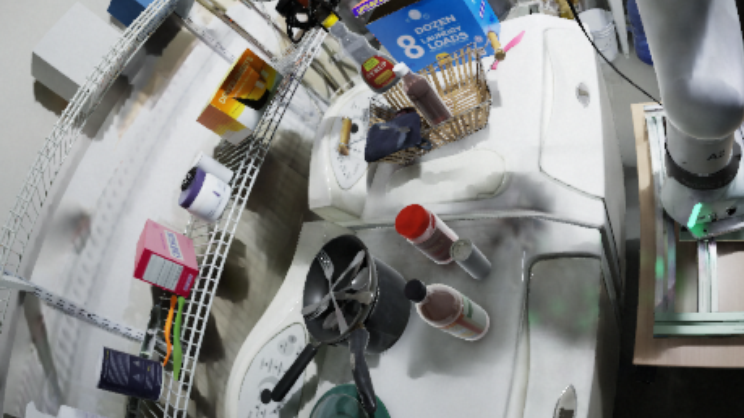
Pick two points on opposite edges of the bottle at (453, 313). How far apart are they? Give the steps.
Physical size ≈ 6.1 cm
Edge pixels: (442, 330), (466, 296)
Apparent size = √((466 - 442)² + (330 - 296)²) = 42 px
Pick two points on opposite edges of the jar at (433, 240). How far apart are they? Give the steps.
Physical size ≈ 6.5 cm
Edge pixels: (424, 254), (446, 225)
Apparent size = √((446 - 424)² + (254 - 225)²) = 36 px
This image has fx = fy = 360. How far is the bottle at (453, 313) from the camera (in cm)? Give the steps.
Distance = focal length × physical size / apparent size = 360 × 6.1 / 42 = 52.3 cm
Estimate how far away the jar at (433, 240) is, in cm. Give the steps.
Distance = focal length × physical size / apparent size = 360 × 6.5 / 36 = 65.0 cm
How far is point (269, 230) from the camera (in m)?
1.083
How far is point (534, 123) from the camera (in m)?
0.720
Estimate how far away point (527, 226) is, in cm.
64.4
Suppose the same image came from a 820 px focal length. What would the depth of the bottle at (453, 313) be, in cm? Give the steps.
Distance = focal length × physical size / apparent size = 820 × 6.1 / 42 = 119.1 cm
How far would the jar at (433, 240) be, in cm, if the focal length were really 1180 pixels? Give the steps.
Distance = focal length × physical size / apparent size = 1180 × 6.5 / 36 = 213.1 cm
